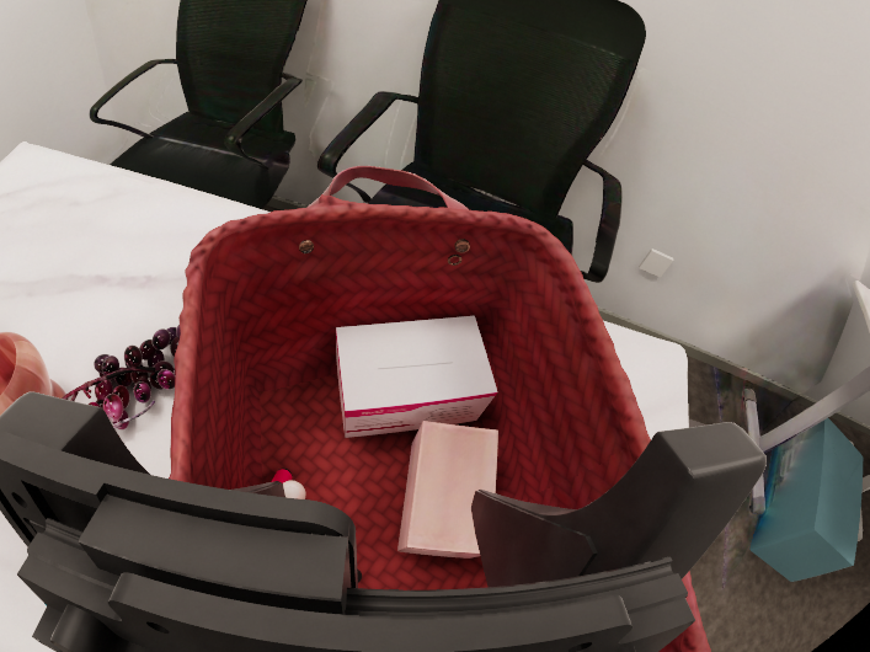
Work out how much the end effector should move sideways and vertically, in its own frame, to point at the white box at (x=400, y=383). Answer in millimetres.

Right 10 millimetres, down 56 millimetres.

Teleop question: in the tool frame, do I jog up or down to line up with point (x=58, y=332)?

Down.

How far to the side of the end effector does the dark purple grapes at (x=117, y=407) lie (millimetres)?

Left 244 millimetres.

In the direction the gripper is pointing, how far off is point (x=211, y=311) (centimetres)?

11.8 centimetres.

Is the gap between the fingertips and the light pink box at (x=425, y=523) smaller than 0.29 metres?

Yes.

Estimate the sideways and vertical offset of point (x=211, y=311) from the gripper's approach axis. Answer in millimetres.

Left 112 millimetres, up 25 millimetres.

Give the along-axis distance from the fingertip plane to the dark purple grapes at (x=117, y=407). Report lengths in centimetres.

13.8 centimetres.

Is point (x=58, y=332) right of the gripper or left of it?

Left.

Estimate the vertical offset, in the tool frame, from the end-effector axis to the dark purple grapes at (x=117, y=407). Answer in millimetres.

Down 81 millimetres.

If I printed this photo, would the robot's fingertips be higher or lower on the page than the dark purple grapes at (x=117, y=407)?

Lower.

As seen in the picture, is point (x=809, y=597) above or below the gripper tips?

Below.

